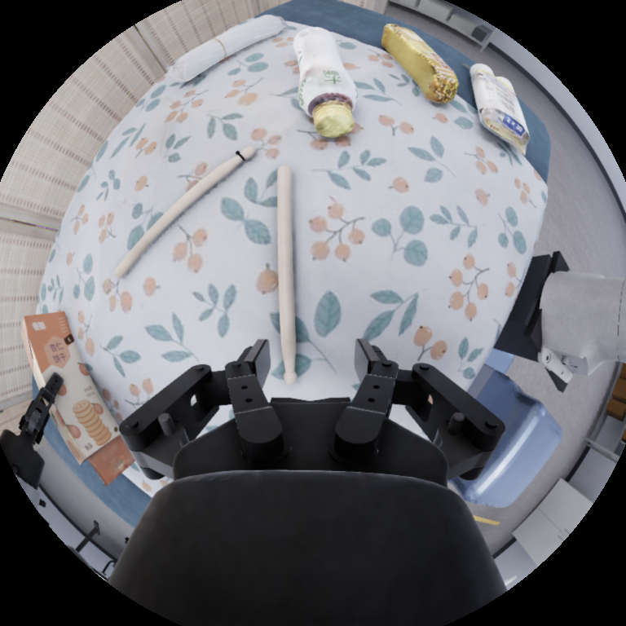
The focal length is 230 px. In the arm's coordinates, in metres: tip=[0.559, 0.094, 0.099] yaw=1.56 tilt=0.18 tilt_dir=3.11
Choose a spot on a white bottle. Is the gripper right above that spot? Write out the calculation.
White bottle: pixel (319, 70)
Spot straight below the gripper: (312, 332)
Gap right in the image ≈ 0.010 m
Gap up in the image ≈ 0.297 m
Image right, in the arm's axes = (cos(yaw), sin(yaw)) = (cos(1.56), sin(1.56)) = (0.011, 1.000)
Image up, in the arm's axes = (-sin(yaw), cos(yaw)) = (-1.000, 0.011)
Move = gap right × image right + gap up × image up = 0.010 × (0.011, 1.000) + 0.297 × (-1.000, 0.011) = (-0.297, 0.013) m
Target = tip + move = (0.559, 0.094) + (-0.297, 0.013) = (0.262, 0.107) m
Distance to move = √((-0.297)² + 0.013²) = 0.297 m
Lined up (within 0.02 m)? 0.297 ≥ 0.02, so no
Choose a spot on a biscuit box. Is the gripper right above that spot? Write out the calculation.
Biscuit box: pixel (112, 456)
Spot straight below the gripper: (312, 332)
Gap right in the image ≈ -0.303 m
Gap up in the image ≈ -0.191 m
Image right, in the arm's axes = (cos(yaw), sin(yaw)) = (cos(1.56), sin(1.56)) = (0.011, 1.000)
Image up, in the arm's axes = (-sin(yaw), cos(yaw)) = (-1.000, 0.011)
Move = gap right × image right + gap up × image up = -0.303 × (0.011, 1.000) + (-0.191) × (-1.000, 0.011) = (0.188, -0.305) m
Target = tip + move = (0.559, 0.094) + (0.188, -0.305) = (0.747, -0.211) m
Distance to move = √(0.188² + (-0.305)²) = 0.358 m
Lined up (within 0.02 m)? 0.358 ≥ 0.02, so no
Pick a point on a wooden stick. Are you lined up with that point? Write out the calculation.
Wooden stick: pixel (284, 310)
Spot straight below the gripper: (312, 332)
Gap right in the image ≈ -0.027 m
Gap up in the image ≈ 0.026 m
Image right, in the arm's axes = (cos(yaw), sin(yaw)) = (cos(1.56), sin(1.56)) = (0.011, 1.000)
Image up, in the arm's axes = (-sin(yaw), cos(yaw)) = (-1.000, 0.011)
Move = gap right × image right + gap up × image up = -0.027 × (0.011, 1.000) + 0.026 × (-1.000, 0.011) = (-0.026, -0.027) m
Target = tip + move = (0.559, 0.094) + (-0.026, -0.027) = (0.533, 0.067) m
Distance to move = √((-0.026)² + (-0.027)²) = 0.037 m
Lined up (within 0.02 m)? 0.037 ≥ 0.02, so no
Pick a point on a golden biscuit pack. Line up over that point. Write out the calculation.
Golden biscuit pack: pixel (439, 80)
Spot straight below the gripper: (312, 332)
Gap right in the image ≈ 0.178 m
Gap up in the image ≈ 0.347 m
Image right, in the arm's axes = (cos(yaw), sin(yaw)) = (cos(1.56), sin(1.56)) = (0.011, 1.000)
Image up, in the arm's axes = (-sin(yaw), cos(yaw)) = (-1.000, 0.011)
Move = gap right × image right + gap up × image up = 0.178 × (0.011, 1.000) + 0.347 × (-1.000, 0.011) = (-0.345, 0.182) m
Target = tip + move = (0.559, 0.094) + (-0.345, 0.182) = (0.214, 0.276) m
Distance to move = √((-0.345)² + 0.182²) = 0.390 m
Already lined up (within 0.02 m)? 0.390 ≥ 0.02, so no
